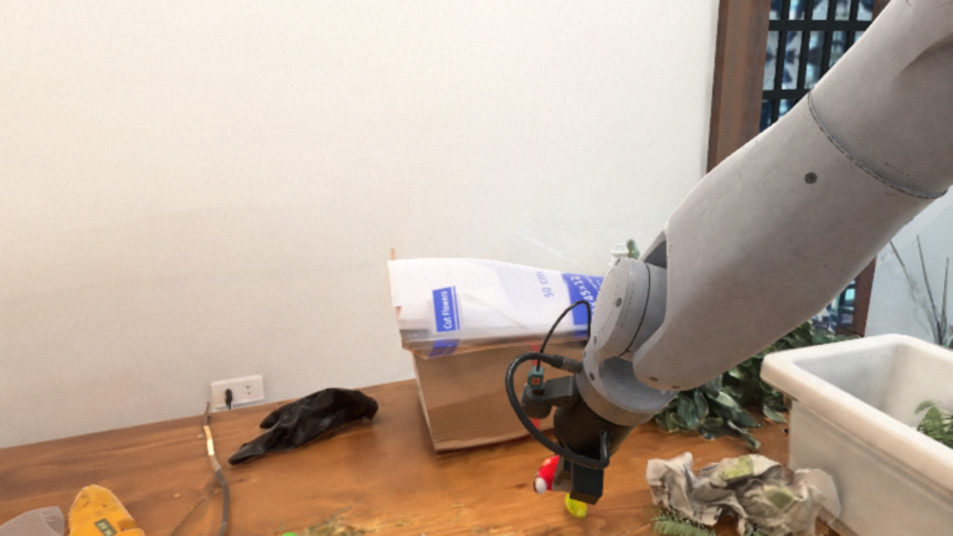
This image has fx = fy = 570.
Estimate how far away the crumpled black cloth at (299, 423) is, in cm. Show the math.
True size ≈ 6.3 cm
Opposite edges: (291, 402), (307, 442)
Apparent size = √((307 − 291)² + (442 − 402)²) = 43 px
Depth = focal length × true size ÷ apparent size = 570 × 6.3 ÷ 43 = 83.5 cm
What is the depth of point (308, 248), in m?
1.49
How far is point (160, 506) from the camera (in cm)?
69.5
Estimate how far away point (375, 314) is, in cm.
158.4
